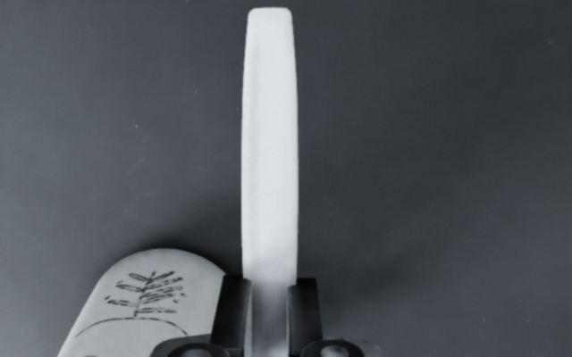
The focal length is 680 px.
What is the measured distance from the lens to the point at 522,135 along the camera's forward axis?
1.090 ft

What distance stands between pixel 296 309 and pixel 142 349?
13.7cm

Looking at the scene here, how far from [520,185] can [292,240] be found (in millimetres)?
217

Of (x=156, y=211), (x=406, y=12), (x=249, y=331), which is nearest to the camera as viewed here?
(x=249, y=331)

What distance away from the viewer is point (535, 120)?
33.0cm

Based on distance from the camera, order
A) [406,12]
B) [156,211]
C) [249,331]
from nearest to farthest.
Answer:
[249,331] < [406,12] < [156,211]

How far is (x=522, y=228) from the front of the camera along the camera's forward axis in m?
0.345

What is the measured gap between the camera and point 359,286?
355mm

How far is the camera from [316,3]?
0.318 meters

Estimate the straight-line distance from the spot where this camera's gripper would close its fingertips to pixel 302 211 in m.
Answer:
0.181

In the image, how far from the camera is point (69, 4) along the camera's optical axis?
0.320m

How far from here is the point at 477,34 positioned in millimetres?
320

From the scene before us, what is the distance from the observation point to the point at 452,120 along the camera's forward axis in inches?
13.04

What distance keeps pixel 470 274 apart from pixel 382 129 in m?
0.091

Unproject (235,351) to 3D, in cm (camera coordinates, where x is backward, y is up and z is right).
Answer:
(-12.7, -3.2, -0.9)

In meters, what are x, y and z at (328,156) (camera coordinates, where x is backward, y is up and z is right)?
(-0.337, 0.011, 0.021)

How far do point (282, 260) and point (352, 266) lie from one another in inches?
7.88

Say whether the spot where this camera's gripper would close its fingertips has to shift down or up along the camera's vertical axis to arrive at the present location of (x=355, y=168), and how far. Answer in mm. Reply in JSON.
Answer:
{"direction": "up", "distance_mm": 39}

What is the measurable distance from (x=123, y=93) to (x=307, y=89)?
0.294 feet

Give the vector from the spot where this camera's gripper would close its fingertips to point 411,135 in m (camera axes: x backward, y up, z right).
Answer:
(-0.168, 0.055, 0.066)

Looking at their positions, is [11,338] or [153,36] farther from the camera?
[11,338]

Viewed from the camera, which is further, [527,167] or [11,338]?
[11,338]

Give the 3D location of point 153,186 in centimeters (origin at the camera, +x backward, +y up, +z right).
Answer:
(-34.3, -0.4, -6.7)

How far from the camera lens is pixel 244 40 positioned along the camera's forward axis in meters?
0.323

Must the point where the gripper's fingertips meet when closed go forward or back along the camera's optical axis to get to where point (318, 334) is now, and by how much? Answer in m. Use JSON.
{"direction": "back", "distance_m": 0.031}

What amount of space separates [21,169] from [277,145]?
23.0cm

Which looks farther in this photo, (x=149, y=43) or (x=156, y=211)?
(x=156, y=211)
